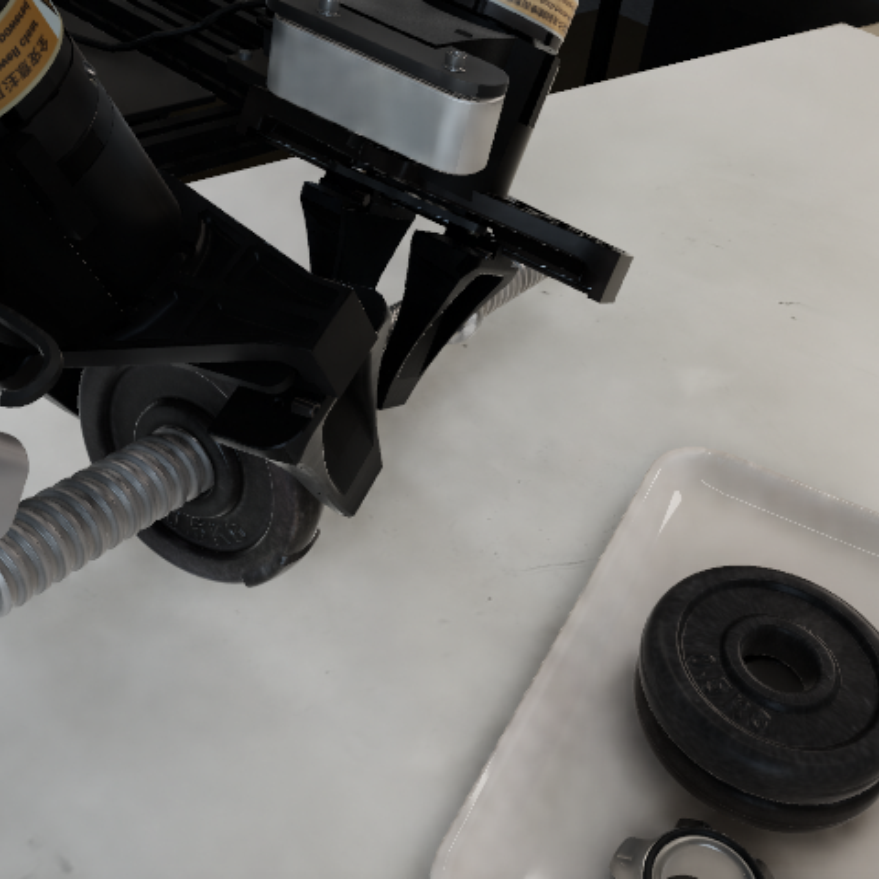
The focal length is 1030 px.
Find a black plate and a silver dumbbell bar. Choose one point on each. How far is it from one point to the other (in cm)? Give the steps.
Black plate: pixel (722, 707), depth ≈ 33.3 cm
Silver dumbbell bar: pixel (138, 477), depth ≈ 30.1 cm
Gap across the image ≈ 19.2 cm
Depth gap = 33.3 − 30.1 = 3.2 cm
Total distance = √(gap across the image² + depth gap²) = √(19.2² + 3.2²) = 19.5 cm
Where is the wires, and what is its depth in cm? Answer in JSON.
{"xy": [213, 17], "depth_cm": 75.5}
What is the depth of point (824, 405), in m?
0.54
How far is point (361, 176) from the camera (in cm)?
36.9
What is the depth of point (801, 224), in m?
0.71
